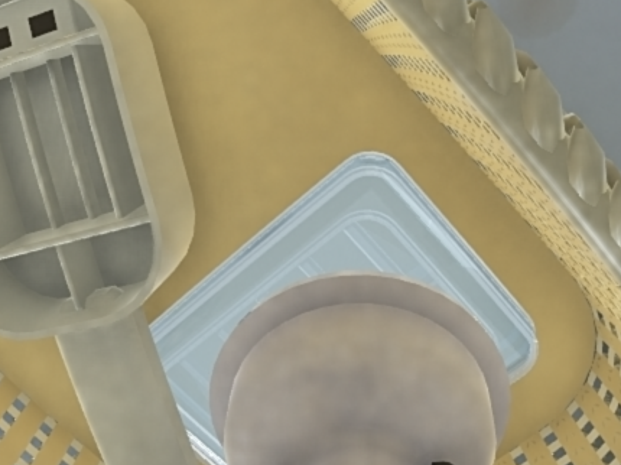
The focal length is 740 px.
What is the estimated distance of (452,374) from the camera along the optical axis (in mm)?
107

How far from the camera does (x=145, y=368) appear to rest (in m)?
0.13

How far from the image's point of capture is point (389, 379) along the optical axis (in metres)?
0.10

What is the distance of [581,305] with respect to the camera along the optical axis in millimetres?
147

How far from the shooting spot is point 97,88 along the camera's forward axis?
0.395ft

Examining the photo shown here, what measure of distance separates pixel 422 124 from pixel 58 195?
7.0cm

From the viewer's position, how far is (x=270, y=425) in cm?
10.8

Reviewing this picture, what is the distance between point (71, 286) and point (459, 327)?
0.07 metres

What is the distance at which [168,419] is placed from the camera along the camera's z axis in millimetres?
132

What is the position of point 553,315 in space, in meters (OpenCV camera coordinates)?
(0.051, 0.018, 0.148)

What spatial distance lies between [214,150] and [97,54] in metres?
0.03

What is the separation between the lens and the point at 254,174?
0.14 metres

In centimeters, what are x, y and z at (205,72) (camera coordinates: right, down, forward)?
(-2.0, -3.0, 13.6)
